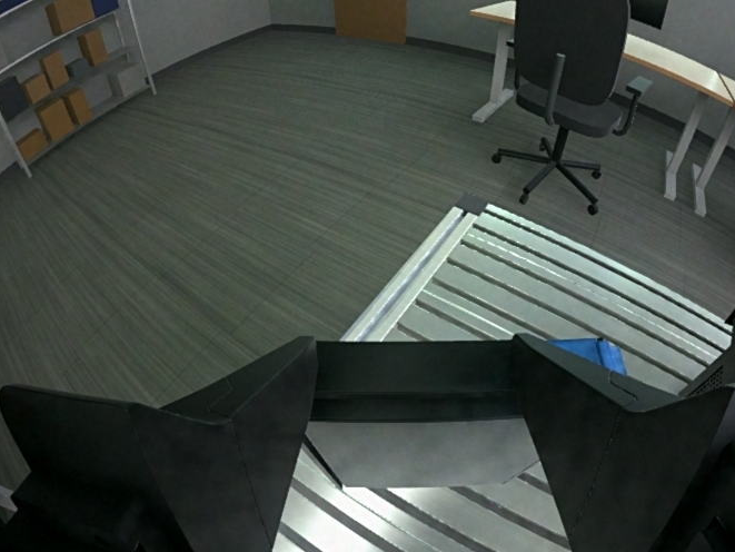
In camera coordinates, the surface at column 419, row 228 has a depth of 171.5 cm.
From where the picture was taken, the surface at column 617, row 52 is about 109.9 cm away.
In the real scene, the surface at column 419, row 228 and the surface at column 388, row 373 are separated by 163.1 cm, point to point.
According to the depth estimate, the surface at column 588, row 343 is 10.8 cm from the camera.
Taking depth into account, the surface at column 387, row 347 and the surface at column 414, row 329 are 31.9 cm apart.
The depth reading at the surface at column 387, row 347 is 12.1 cm.
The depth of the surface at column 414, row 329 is 43.5 cm.
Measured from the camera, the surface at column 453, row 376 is 11.3 cm away.
